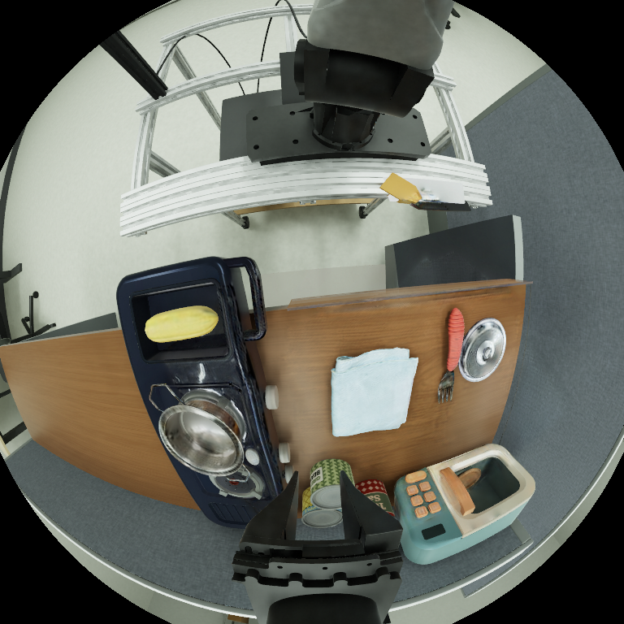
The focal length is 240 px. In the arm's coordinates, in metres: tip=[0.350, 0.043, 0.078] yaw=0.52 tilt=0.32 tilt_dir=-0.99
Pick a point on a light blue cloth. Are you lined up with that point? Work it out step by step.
Light blue cloth: at (357, 391)
Going straight down, the gripper lands at: (314, 400)
Offset right in the picture ≈ 0.050 m
Offset up in the picture ≈ 0.017 m
Picture right, in the arm's axes = (cos(yaw), sin(yaw)) = (cos(0.52), sin(0.52)) = (0.868, 0.497)
Picture up, in the arm's axes = (-sin(yaw), cos(yaw)) = (-0.497, 0.868)
Move = offset right · picture right + offset up · picture up = 0.050 · (0.868, 0.497) + 0.017 · (-0.497, 0.868) = (0.035, 0.040) m
Target = tip + move = (0.350, 0.043) + (0.035, 0.040) = (0.385, 0.083) m
Length of the move = √(0.035² + 0.040²) = 0.053 m
Lined up (within 0.02 m)? 0.053 ≥ 0.02, so no
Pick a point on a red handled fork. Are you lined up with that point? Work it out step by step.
Red handled fork: at (452, 358)
Going straight down, the gripper lands at: (314, 400)
Offset right in the picture ≈ 0.172 m
Offset up in the picture ≈ 0.053 m
Picture right, in the arm's axes = (cos(yaw), sin(yaw)) = (cos(0.52), sin(0.52)) = (0.868, 0.497)
Picture up, in the arm's axes = (-sin(yaw), cos(yaw)) = (-0.497, 0.868)
Move = offset right · picture right + offset up · picture up = 0.172 · (0.868, 0.497) + 0.053 · (-0.497, 0.868) = (0.123, 0.131) m
Target = tip + move = (0.350, 0.043) + (0.123, 0.131) = (0.473, 0.174) m
Length of the move = √(0.123² + 0.131²) = 0.180 m
Lined up (within 0.02 m)? 0.180 ≥ 0.02, so no
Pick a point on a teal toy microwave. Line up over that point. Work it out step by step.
Teal toy microwave: at (446, 526)
Going straight down, the gripper lands at: (314, 400)
Offset right in the picture ≈ 0.173 m
Offset up in the picture ≈ -0.155 m
Picture right, in the arm's axes = (cos(yaw), sin(yaw)) = (cos(0.52), sin(0.52)) = (0.868, 0.497)
Picture up, in the arm's axes = (-sin(yaw), cos(yaw)) = (-0.497, 0.868)
Move = offset right · picture right + offset up · picture up = 0.173 · (0.868, 0.497) + (-0.155) · (-0.497, 0.868) = (0.227, -0.049) m
Target = tip + move = (0.350, 0.043) + (0.227, -0.049) = (0.577, -0.006) m
Length of the move = √(0.227² + (-0.049)²) = 0.232 m
Lined up to begin with (within 0.02 m)? 0.232 ≥ 0.02, so no
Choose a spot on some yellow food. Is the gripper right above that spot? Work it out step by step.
Yellow food: at (159, 331)
Going straight down, the gripper lands at: (314, 400)
Offset right in the picture ≈ -0.160 m
Offset up in the picture ≈ 0.099 m
Picture right, in the arm's axes = (cos(yaw), sin(yaw)) = (cos(0.52), sin(0.52)) = (0.868, 0.497)
Picture up, in the arm's axes = (-sin(yaw), cos(yaw)) = (-0.497, 0.868)
Move = offset right · picture right + offset up · picture up = -0.160 · (0.868, 0.497) + 0.099 · (-0.497, 0.868) = (-0.188, 0.006) m
Target = tip + move = (0.350, 0.043) + (-0.188, 0.006) = (0.162, 0.049) m
Length of the move = √((-0.188)² + 0.006²) = 0.188 m
Lined up (within 0.02 m)? 0.188 ≥ 0.02, so no
